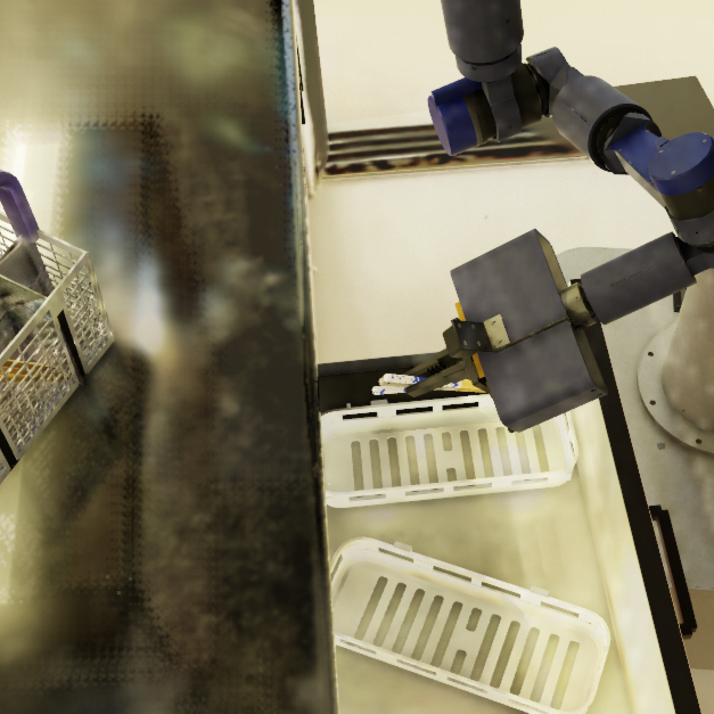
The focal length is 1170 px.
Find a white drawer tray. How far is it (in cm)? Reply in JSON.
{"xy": [350, 593], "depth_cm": 116.5}
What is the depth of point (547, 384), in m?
0.947
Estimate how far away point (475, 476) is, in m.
1.247
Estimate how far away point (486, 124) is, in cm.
117.8
